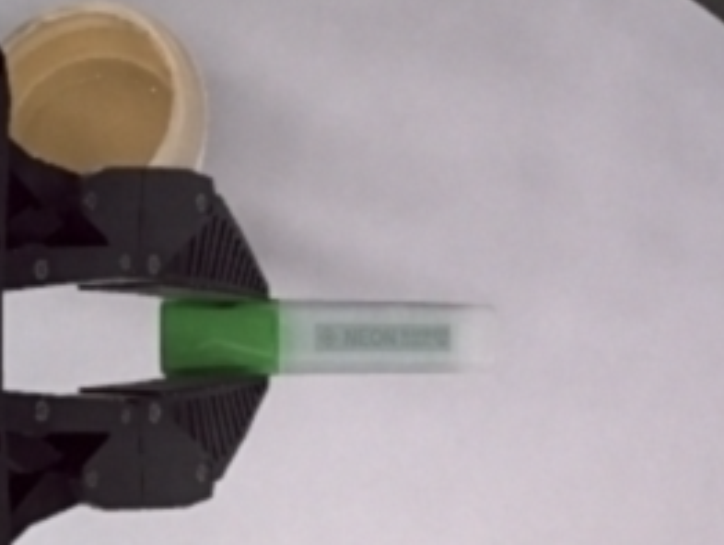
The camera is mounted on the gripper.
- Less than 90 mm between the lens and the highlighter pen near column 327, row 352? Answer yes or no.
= No.
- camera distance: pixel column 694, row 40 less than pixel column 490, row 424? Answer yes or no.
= No.
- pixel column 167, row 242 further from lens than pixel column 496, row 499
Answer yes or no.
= No.
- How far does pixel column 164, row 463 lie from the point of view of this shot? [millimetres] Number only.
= 144
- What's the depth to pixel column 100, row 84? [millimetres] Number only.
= 335
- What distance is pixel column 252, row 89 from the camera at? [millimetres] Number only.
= 361
